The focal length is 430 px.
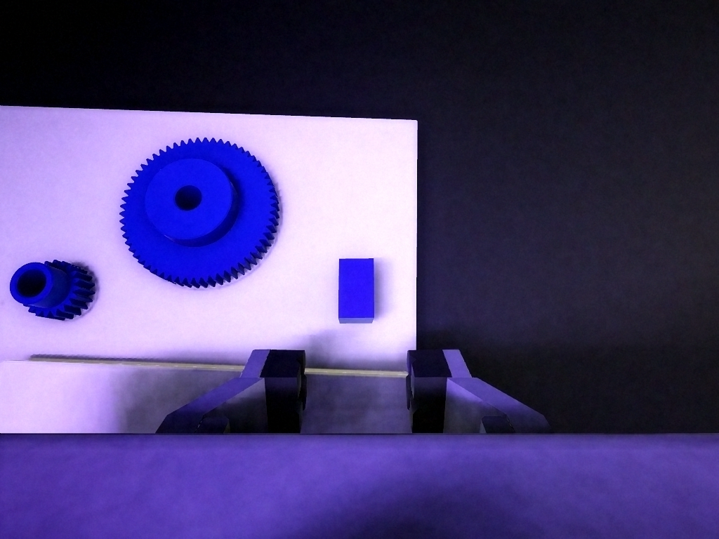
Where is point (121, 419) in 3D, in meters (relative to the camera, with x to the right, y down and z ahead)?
(-0.083, 0.052, 0.152)

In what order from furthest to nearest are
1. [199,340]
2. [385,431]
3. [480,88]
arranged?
[480,88] → [199,340] → [385,431]

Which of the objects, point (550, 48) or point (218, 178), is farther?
point (550, 48)

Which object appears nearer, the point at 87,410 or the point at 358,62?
the point at 87,410

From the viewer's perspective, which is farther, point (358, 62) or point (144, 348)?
point (358, 62)

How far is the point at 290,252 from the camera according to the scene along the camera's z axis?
7.09 inches

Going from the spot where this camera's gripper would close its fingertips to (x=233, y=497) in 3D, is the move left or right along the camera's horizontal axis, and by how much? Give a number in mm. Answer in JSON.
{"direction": "left", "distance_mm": 17}

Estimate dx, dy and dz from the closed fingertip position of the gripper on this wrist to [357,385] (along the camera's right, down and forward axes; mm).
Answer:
(0, 12, 25)

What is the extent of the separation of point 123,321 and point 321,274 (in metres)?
0.081

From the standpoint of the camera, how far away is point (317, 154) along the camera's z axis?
0.191 m

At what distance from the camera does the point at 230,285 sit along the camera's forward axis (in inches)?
6.96

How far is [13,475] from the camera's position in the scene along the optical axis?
0.066 m

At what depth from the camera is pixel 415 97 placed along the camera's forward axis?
0.671 ft

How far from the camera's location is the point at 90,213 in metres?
0.184

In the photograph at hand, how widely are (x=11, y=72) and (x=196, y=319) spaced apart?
0.156m

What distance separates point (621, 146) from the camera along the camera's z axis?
0.653 ft

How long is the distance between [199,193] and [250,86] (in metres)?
0.066

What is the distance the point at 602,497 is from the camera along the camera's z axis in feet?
0.204

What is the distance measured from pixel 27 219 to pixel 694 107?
0.303 meters

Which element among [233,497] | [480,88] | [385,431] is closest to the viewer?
[233,497]

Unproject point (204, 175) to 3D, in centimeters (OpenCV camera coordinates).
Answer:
(-5.9, -3.6, 16.6)

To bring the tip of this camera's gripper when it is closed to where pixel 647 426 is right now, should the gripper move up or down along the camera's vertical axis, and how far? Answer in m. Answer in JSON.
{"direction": "down", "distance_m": 0.032}

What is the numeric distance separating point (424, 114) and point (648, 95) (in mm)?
107

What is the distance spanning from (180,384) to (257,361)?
0.181 feet

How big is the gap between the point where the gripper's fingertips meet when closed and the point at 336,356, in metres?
0.042

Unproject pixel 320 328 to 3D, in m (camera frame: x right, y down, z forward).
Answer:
(-0.016, 0.023, 0.173)

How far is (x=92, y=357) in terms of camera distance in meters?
0.170
